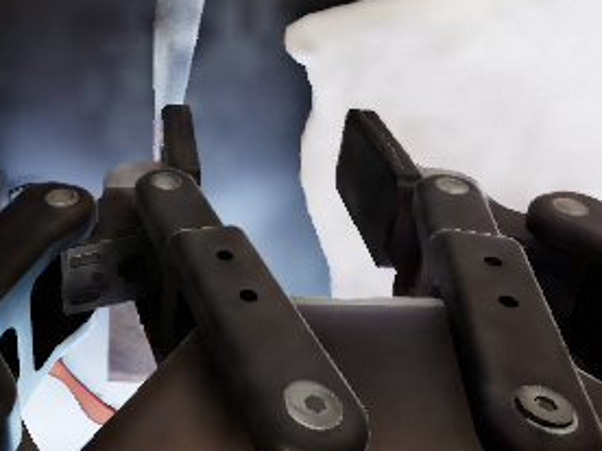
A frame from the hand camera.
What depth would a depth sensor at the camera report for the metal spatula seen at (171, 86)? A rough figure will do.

about 30 cm

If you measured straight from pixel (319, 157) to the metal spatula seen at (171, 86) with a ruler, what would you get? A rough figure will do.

about 8 cm

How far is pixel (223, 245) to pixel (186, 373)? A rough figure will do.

about 2 cm

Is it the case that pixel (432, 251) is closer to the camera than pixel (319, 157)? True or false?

true

